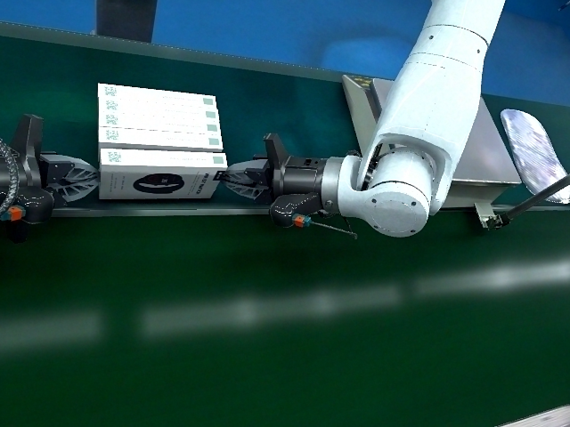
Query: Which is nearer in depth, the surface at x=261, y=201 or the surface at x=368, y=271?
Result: the surface at x=261, y=201
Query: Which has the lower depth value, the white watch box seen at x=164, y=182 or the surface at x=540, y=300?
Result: the white watch box seen at x=164, y=182
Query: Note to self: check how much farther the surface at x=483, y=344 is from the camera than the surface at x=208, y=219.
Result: 10.1 cm
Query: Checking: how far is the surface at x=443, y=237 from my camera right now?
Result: 83.4 cm
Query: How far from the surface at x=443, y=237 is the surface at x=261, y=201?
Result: 42.3 cm
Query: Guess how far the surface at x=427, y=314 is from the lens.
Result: 74.0 cm
